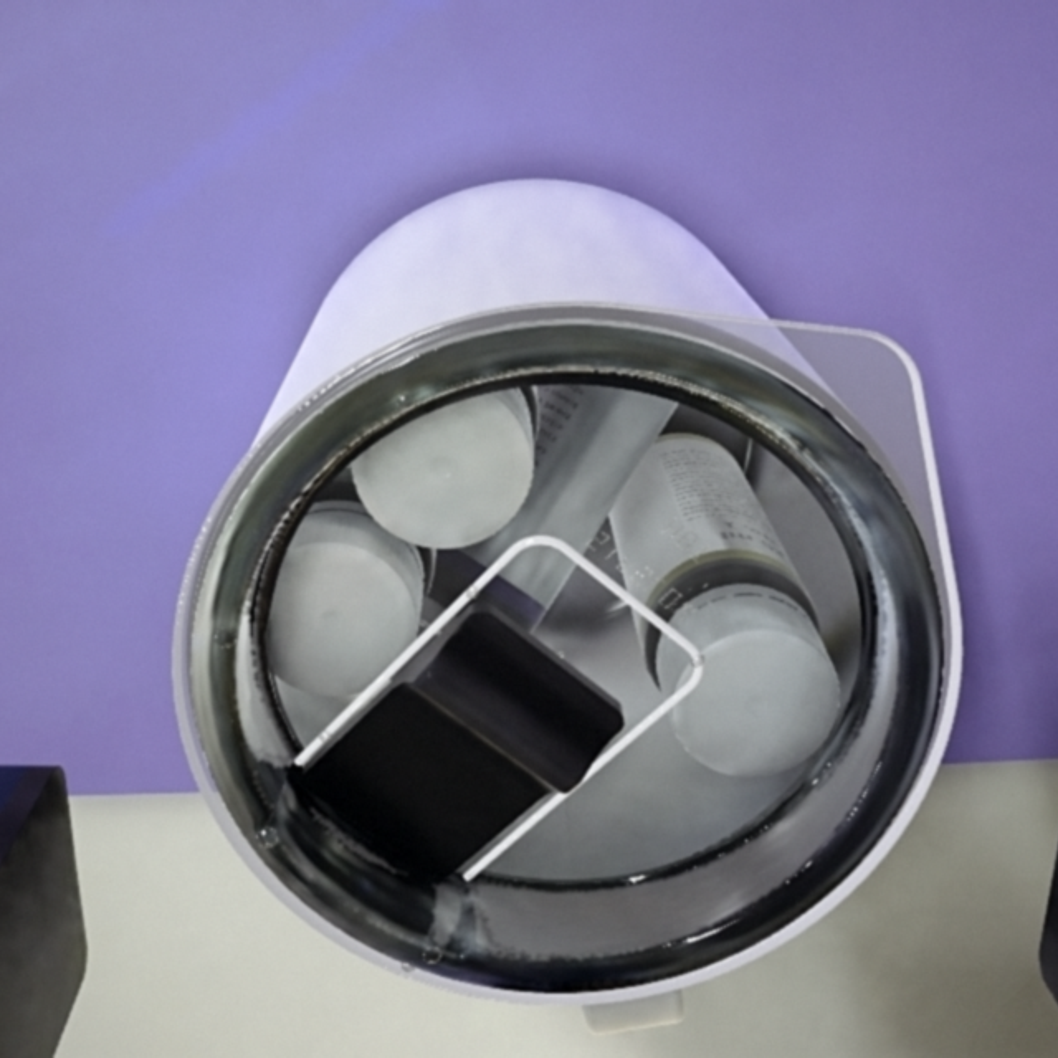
Would the cup lid make it through a 4.9 in-wide passage? Reply YES or NO. YES
